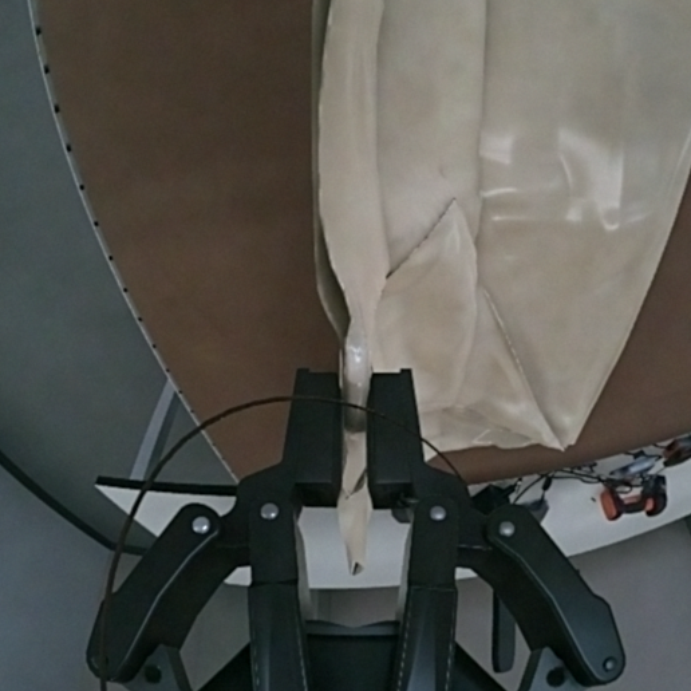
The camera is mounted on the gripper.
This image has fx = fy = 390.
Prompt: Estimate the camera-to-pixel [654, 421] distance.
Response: 53.2 centimetres.

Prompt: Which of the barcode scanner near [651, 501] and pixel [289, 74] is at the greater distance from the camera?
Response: The barcode scanner near [651, 501], I'd say.

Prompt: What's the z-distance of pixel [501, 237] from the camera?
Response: That's 31.3 centimetres.

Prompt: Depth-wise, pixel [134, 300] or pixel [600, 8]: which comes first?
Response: Pixel [600, 8] is nearer the lens.

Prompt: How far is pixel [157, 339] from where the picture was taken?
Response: About 41.1 centimetres.

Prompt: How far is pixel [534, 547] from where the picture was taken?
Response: It's roughly 8.5 centimetres from the lens.

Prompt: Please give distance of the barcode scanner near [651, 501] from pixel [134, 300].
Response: Approximately 105.3 centimetres.

